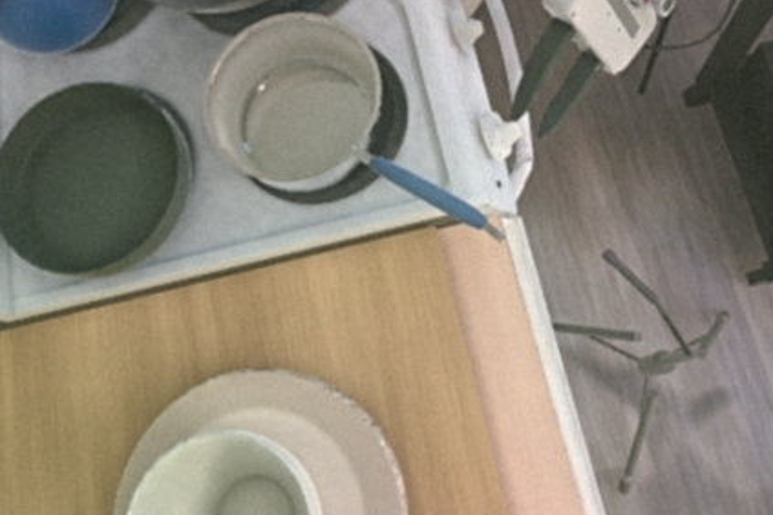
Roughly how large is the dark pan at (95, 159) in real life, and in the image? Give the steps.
Physical size ≈ 20.5 cm
Opposite edges: (18, 254), (163, 109)
Size in pixels = √((163 - 18)² + (254 - 109)²) = 205 px
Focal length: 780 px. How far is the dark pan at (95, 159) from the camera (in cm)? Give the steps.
Depth = focal length · physical size / size in pixels = 780 · 20.5 / 205 = 78.0 cm
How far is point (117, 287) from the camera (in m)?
0.788
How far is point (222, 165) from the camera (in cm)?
81.6
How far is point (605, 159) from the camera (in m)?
1.680
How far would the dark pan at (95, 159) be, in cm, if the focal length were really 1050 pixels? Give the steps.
Depth = focal length · physical size / size in pixels = 1050 · 20.5 / 205 = 105.0 cm
